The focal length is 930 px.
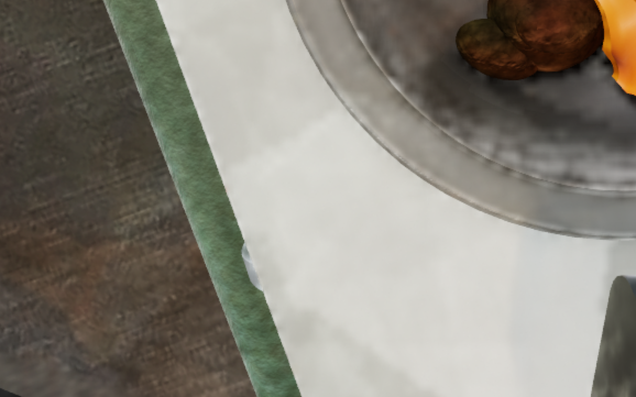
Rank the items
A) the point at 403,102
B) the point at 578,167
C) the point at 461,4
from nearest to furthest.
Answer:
the point at 403,102 → the point at 578,167 → the point at 461,4

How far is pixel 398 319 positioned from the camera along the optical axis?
0.733 ft

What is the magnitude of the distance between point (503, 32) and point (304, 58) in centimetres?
6.4

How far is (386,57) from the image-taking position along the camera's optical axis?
0.236 meters

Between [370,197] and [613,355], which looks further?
[370,197]

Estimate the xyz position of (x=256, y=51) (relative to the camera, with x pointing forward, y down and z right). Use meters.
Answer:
(0.217, -0.034, -0.014)

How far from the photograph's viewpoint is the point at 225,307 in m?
0.662

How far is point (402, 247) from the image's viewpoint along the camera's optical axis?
22.1cm

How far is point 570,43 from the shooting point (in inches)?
9.43

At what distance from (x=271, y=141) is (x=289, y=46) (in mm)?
23

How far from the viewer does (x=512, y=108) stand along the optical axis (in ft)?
0.841

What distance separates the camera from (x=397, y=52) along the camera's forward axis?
9.62 inches

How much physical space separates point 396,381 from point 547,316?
0.039 metres

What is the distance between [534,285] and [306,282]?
2.14 inches

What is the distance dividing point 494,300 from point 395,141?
45mm

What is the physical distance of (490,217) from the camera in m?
0.220

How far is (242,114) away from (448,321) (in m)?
0.070

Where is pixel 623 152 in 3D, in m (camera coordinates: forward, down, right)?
(0.244, -0.012, 0.080)

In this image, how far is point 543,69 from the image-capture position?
0.254 m

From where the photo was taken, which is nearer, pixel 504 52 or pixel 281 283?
pixel 281 283

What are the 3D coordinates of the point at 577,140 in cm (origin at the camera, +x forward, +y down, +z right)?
(25.0, -1.6, 7.0)

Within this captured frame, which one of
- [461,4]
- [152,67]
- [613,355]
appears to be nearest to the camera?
[613,355]

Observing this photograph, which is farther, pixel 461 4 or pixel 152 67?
pixel 152 67
